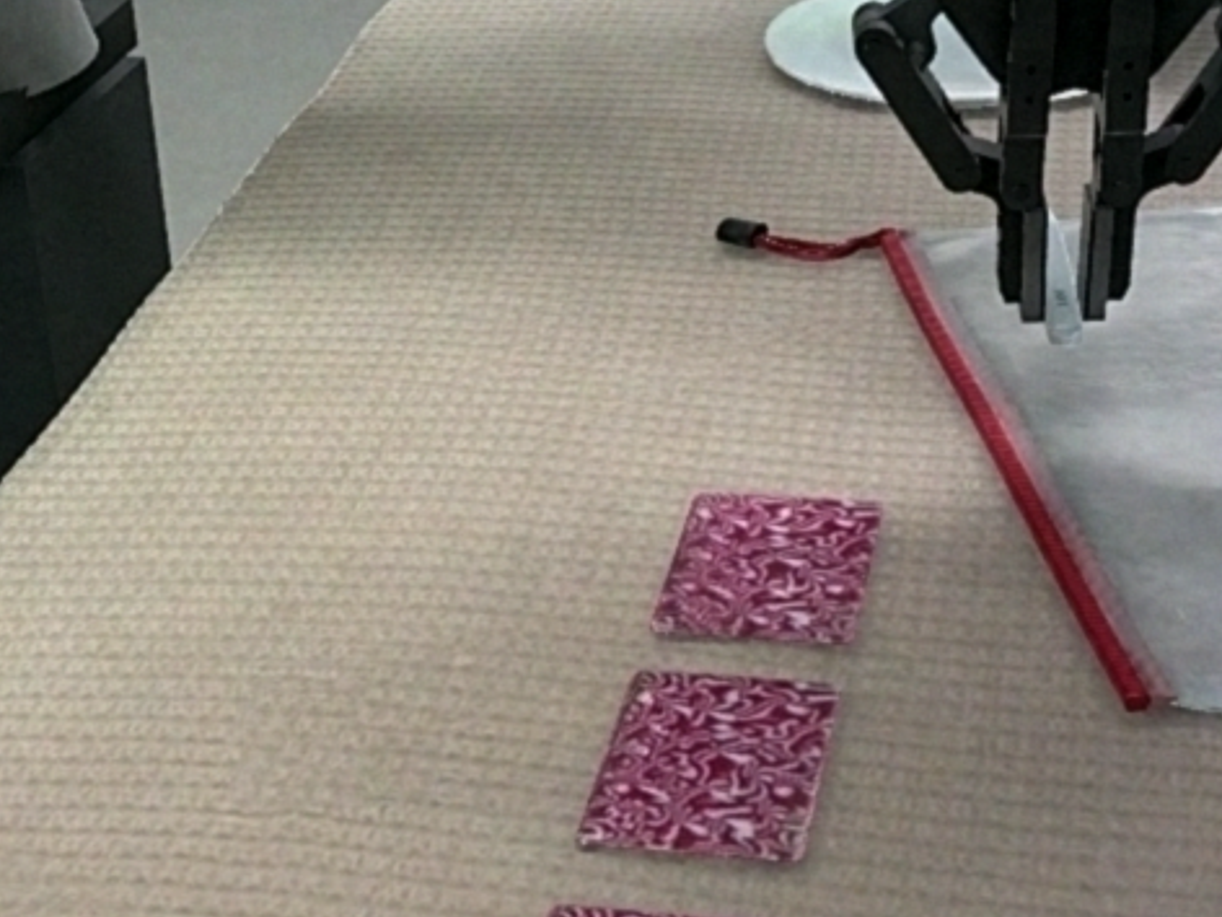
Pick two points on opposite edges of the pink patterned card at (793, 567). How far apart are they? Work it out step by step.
True size ≈ 5.7 cm
Opposite edges: (673, 560), (866, 572)
Size in pixels = √((866 - 673)² + (572 - 560)²) = 193 px
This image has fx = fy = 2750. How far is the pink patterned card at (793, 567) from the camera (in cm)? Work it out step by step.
Distance = focal length · true size / size in pixels = 2750 · 5.7 / 193 = 81.2 cm
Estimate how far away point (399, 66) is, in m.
1.240
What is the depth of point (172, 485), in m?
0.909
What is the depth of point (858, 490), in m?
0.860
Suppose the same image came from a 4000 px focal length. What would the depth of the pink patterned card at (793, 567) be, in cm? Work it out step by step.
Distance = focal length · true size / size in pixels = 4000 · 5.7 / 193 = 118.1 cm
